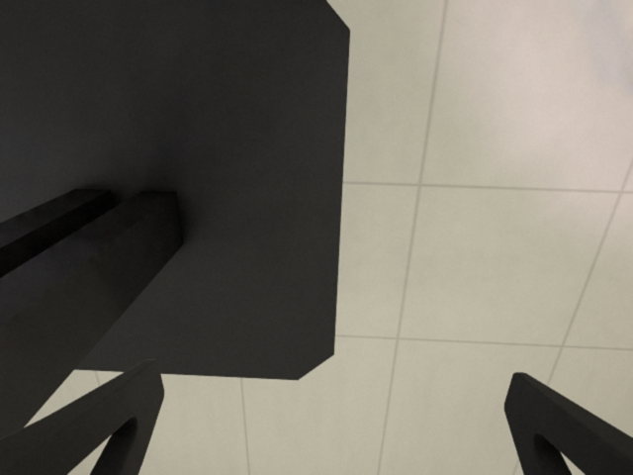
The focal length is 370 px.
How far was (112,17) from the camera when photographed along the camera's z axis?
0.427 metres

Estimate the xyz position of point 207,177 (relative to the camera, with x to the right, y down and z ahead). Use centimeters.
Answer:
(-15.0, -8.2, 50.2)

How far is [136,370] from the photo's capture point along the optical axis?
0.095 m

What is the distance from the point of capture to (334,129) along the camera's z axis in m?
0.468

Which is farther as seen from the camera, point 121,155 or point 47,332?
point 121,155

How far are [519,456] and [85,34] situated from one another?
558 millimetres

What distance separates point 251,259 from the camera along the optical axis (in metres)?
0.552

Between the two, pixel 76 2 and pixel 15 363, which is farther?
pixel 76 2

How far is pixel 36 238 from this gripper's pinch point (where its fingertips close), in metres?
0.413

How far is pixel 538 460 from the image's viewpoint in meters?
0.088

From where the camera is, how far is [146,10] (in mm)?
422

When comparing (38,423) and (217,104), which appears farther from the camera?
(217,104)

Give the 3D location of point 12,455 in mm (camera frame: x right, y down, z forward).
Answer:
(-51, 36, 61)

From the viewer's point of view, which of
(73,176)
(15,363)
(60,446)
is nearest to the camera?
(60,446)

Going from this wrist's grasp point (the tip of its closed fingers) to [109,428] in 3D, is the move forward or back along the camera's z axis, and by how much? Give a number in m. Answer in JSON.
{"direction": "back", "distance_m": 0.023}

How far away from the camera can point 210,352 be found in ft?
2.068

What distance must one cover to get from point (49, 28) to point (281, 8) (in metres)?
0.277

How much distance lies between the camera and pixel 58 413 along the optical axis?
7.4 cm

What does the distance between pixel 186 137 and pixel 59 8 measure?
193mm

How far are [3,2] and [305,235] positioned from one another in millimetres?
452

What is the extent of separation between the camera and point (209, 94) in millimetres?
457

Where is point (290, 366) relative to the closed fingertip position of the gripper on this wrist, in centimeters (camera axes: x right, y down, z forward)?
(-5.0, 18.2, 53.0)

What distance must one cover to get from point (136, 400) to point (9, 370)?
0.759 ft

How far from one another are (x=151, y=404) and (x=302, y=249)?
1.447 feet

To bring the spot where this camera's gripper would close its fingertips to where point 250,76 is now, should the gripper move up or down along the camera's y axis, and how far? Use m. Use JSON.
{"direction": "up", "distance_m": 0.238}

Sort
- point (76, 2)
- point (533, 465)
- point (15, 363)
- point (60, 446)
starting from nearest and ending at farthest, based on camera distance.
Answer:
point (60, 446) < point (533, 465) < point (15, 363) < point (76, 2)

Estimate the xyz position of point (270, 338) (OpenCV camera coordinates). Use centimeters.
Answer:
(-7.7, 16.9, 61.2)
